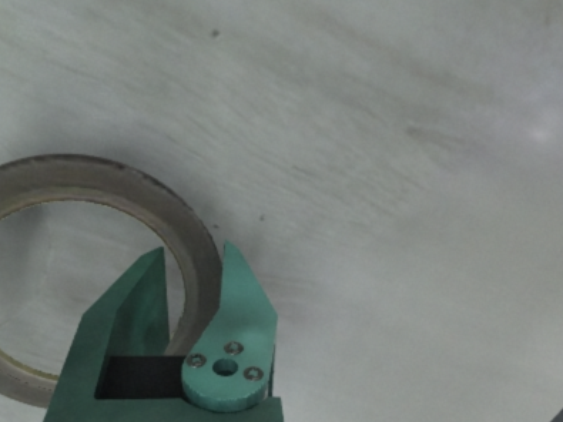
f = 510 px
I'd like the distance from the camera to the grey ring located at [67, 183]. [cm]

Roughly 15.1 cm from the viewpoint.

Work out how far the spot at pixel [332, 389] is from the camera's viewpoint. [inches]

Its depth is about 9.7 in.

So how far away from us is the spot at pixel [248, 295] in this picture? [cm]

Around 14.1 cm.

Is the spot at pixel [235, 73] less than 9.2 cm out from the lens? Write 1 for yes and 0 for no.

0

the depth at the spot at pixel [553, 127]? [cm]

Depth: 20.7 cm.

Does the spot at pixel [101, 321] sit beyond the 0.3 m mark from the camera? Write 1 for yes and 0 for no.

0

